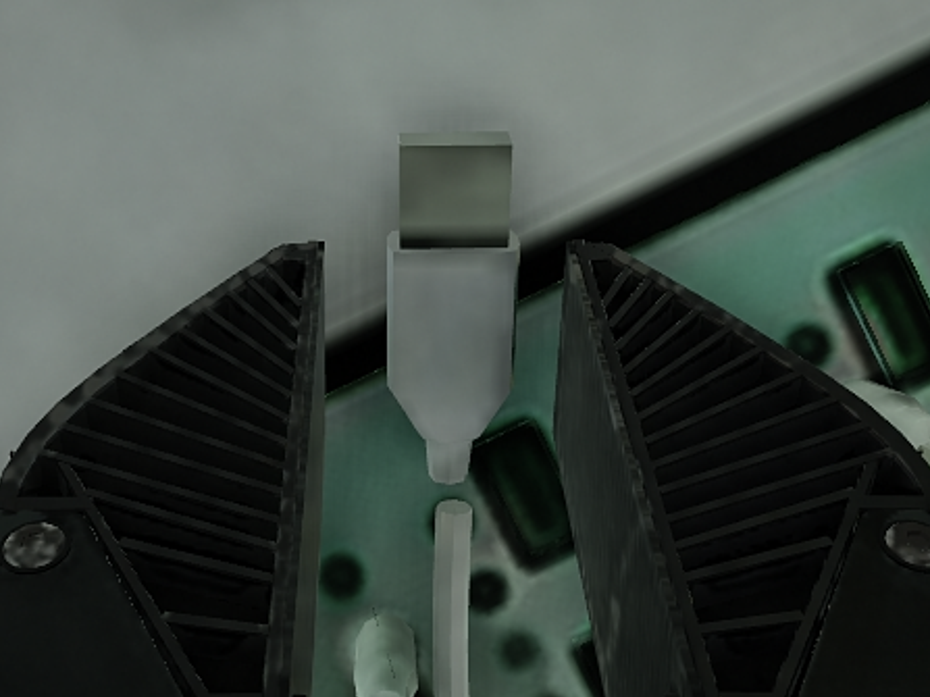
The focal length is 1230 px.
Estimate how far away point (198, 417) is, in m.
0.11
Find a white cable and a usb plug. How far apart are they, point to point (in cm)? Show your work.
White cable: at (448, 650), depth ≈ 14.5 cm
Usb plug: at (448, 344), depth ≈ 13.9 cm
Gap across the image ≈ 3.6 cm
Depth gap = 14.5 - 13.9 = 0.6 cm
Total distance = sqrt(gap across the image^2 + depth gap^2) = sqrt(3.6^2 + 0.6^2) = 3.6 cm
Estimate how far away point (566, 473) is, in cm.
13.3
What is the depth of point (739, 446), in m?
0.10
